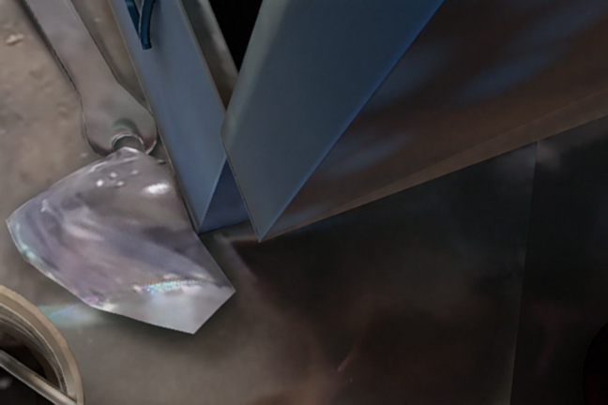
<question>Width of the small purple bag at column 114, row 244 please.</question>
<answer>7.7 centimetres</answer>
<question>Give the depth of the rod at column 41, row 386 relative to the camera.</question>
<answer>24.2 centimetres</answer>
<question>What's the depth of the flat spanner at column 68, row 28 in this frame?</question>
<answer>40.3 centimetres</answer>
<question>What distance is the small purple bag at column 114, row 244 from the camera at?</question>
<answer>34.9 centimetres</answer>
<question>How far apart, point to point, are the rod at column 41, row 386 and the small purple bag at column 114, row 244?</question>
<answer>11.7 centimetres</answer>
